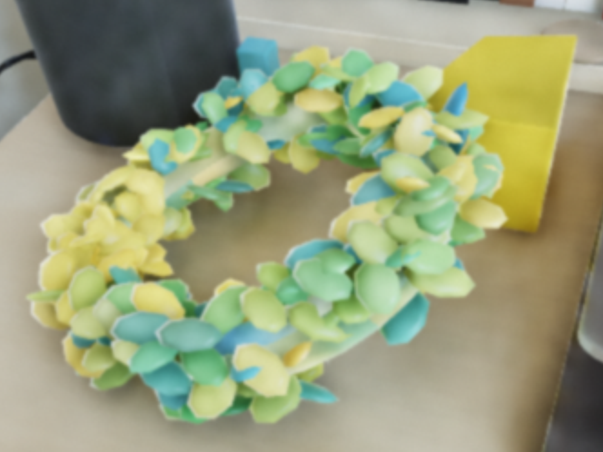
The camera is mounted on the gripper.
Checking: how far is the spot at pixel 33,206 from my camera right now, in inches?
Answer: Roughly 14.8 in from the viewpoint.
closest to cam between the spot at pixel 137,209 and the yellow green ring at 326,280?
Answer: The yellow green ring at 326,280.
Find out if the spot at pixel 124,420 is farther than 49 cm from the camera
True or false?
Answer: False.
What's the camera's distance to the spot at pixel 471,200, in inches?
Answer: 10.3 in or so.
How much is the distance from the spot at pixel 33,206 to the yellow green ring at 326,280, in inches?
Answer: Somewhere around 7.9 in.
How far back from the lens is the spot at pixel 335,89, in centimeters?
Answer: Looks like 31.5 cm.
